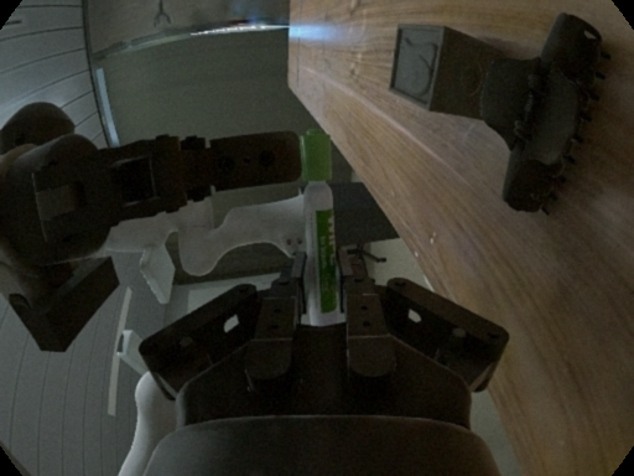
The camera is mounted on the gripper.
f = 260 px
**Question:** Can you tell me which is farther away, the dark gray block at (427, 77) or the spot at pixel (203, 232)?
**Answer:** The spot at pixel (203, 232) sits farther back.

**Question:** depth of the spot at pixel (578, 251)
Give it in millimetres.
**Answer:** The spot at pixel (578, 251) sits about 89 millimeters away.

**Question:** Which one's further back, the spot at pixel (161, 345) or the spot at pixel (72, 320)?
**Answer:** The spot at pixel (72, 320), it's more distant.

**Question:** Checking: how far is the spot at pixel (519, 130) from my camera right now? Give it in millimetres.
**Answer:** It's roughly 79 millimeters from the lens.

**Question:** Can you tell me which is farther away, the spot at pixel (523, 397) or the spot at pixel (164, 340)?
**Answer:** The farther one is the spot at pixel (523, 397).

